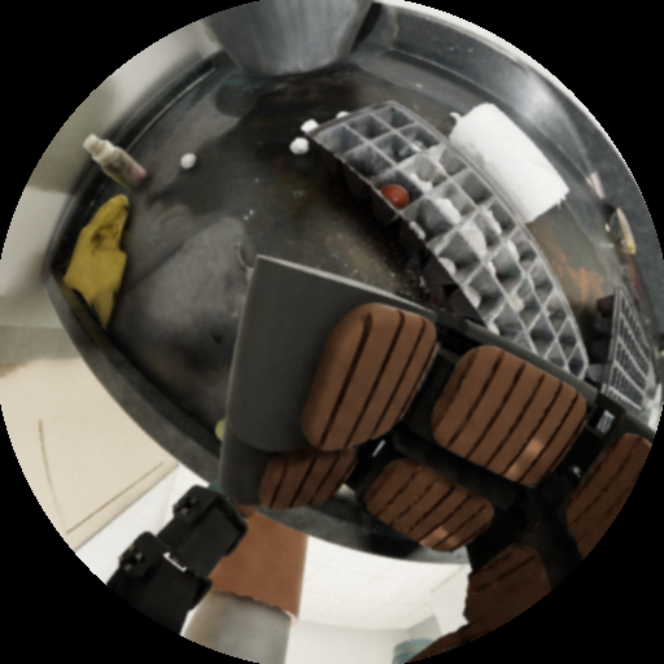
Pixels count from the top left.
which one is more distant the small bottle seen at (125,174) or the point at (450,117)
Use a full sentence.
For the small bottle seen at (125,174) versus the point at (450,117), the deeper object is the point at (450,117).
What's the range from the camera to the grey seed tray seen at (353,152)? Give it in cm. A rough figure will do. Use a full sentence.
The distance between the lens and the grey seed tray seen at (353,152) is 12 cm.
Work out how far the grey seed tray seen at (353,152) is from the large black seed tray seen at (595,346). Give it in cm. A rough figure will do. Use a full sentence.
The grey seed tray seen at (353,152) and the large black seed tray seen at (595,346) sit about 31 cm from each other.
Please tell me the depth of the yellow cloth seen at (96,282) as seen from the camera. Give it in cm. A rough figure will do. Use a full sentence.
By my estimate, the yellow cloth seen at (96,282) is 14 cm from the camera.
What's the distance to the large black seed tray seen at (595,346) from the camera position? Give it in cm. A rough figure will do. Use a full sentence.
The estimated depth of the large black seed tray seen at (595,346) from the camera is 14 cm.
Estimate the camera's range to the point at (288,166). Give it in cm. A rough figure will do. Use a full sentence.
The camera sees the point at (288,166) at a depth of 16 cm.
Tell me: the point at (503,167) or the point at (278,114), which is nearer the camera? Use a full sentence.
Depth-wise, of the point at (503,167) and the point at (278,114), the nearer is the point at (503,167).
